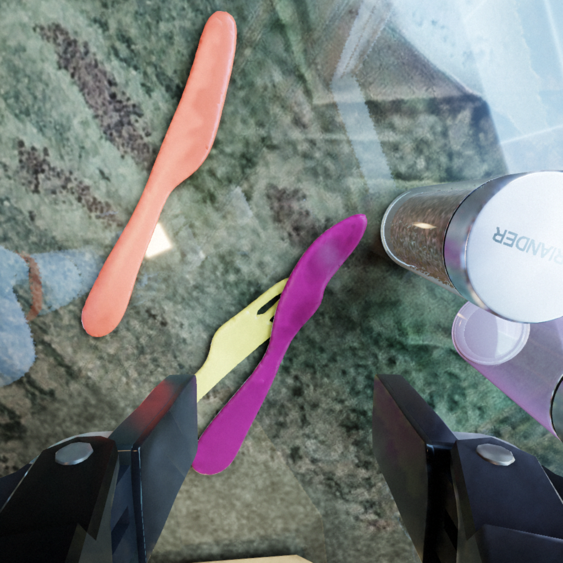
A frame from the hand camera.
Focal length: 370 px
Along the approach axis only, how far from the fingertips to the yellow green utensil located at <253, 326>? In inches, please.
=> Approximately 3.9 inches
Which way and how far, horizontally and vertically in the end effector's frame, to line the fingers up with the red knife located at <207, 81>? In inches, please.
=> 1.4 inches to the left / 4.8 inches up
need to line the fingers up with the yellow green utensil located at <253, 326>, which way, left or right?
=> Left
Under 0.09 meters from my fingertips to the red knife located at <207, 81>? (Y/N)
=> N
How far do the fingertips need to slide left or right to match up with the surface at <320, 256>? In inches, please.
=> 0.8 inches to the right
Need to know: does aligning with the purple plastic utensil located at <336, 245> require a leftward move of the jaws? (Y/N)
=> N
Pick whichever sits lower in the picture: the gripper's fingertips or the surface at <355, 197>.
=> The gripper's fingertips
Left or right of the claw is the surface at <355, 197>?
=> Right
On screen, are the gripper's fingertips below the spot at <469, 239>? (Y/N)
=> Y
